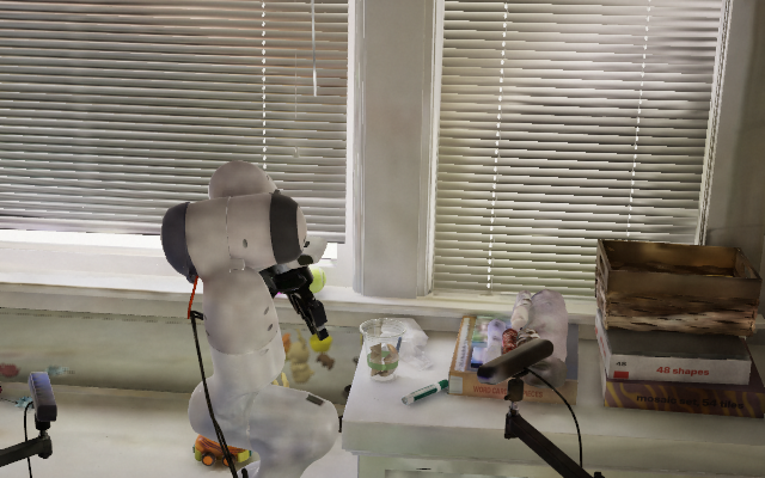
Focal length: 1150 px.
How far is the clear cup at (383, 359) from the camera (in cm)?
235.5
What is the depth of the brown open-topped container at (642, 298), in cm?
234.8
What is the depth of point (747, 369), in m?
2.192
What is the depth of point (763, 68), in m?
2.305
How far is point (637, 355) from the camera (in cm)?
220.1
